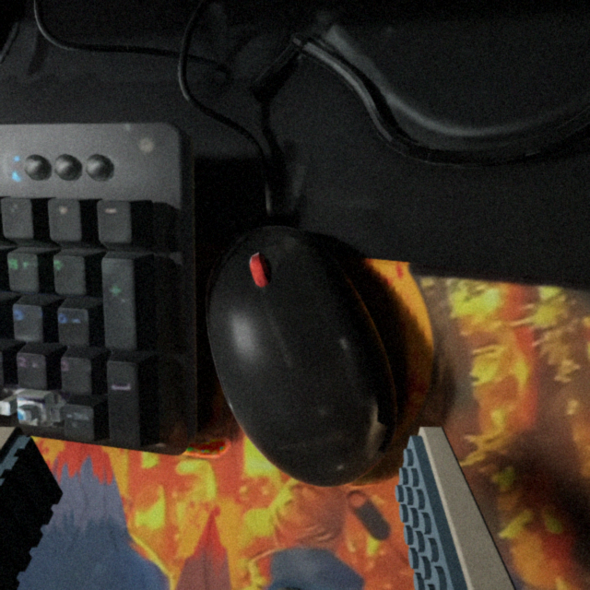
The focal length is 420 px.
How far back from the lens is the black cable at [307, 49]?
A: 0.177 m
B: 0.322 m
A
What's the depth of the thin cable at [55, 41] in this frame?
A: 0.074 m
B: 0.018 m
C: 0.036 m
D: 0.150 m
D
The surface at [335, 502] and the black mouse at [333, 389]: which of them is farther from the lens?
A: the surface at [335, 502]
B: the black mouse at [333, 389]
A
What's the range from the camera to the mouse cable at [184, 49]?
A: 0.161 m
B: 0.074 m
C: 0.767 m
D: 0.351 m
A
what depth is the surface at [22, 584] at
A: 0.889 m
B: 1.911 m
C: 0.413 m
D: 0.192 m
D
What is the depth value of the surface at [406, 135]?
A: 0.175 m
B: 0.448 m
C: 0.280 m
A
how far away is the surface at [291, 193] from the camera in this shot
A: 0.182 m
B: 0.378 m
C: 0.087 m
A
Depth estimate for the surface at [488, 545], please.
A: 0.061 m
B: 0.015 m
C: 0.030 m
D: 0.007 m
A
